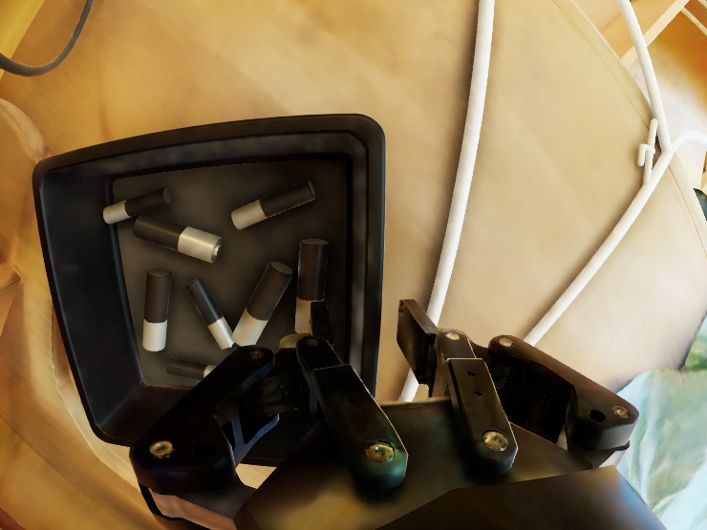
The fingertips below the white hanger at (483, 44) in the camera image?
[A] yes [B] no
[A]
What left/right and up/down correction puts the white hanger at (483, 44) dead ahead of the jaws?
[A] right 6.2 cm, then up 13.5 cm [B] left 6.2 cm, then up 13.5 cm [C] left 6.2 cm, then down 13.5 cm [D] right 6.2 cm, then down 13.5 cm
[A]
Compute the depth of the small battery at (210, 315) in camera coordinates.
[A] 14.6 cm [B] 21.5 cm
[B]
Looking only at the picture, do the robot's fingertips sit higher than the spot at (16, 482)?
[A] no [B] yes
[B]
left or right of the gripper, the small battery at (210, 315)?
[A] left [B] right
[A]
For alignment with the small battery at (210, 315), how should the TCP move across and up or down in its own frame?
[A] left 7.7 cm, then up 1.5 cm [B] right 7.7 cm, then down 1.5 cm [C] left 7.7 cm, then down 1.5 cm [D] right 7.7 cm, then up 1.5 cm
[C]
